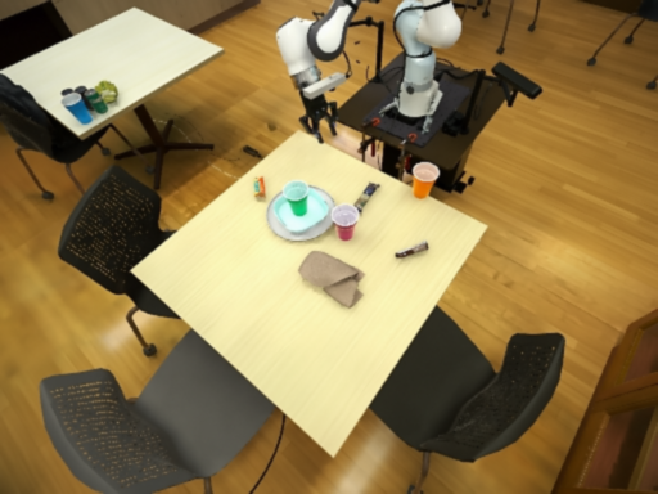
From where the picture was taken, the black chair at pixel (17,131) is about 1.87 metres away.
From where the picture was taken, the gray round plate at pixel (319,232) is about 1.28 metres away.
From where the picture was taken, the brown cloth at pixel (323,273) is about 1.15 metres away.
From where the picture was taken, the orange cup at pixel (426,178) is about 1.33 metres away.
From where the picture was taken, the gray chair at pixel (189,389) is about 1.30 metres away.
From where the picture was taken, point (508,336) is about 1.75 metres away.
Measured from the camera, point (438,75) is 1.57 metres away.
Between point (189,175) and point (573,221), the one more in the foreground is point (573,221).
